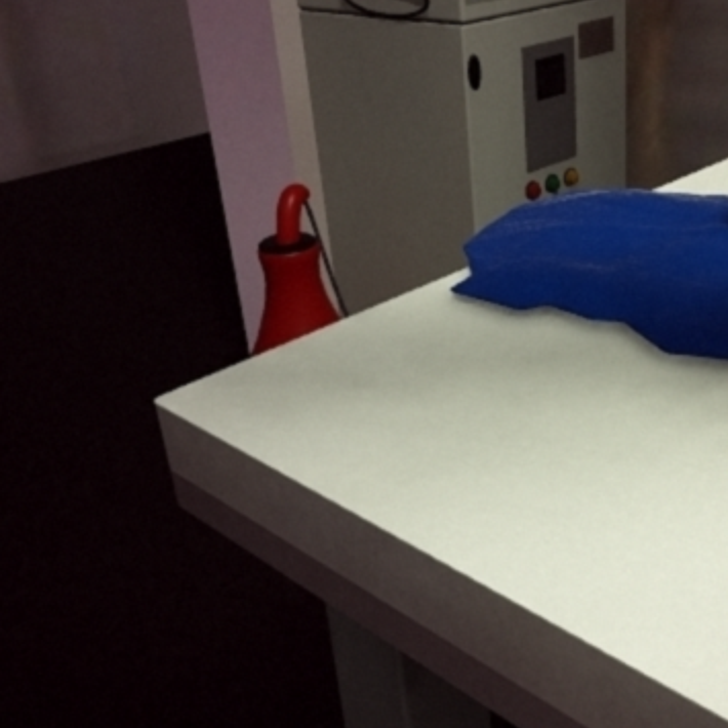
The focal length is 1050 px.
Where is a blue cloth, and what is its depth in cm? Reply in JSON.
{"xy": [587, 240], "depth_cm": 53.2}
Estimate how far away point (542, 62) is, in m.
1.634
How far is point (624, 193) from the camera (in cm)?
59.6
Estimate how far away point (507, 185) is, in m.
1.660
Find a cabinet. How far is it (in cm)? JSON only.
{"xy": [554, 109], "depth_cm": 168.8}
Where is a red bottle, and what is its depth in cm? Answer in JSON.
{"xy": [294, 255], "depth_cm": 159.5}
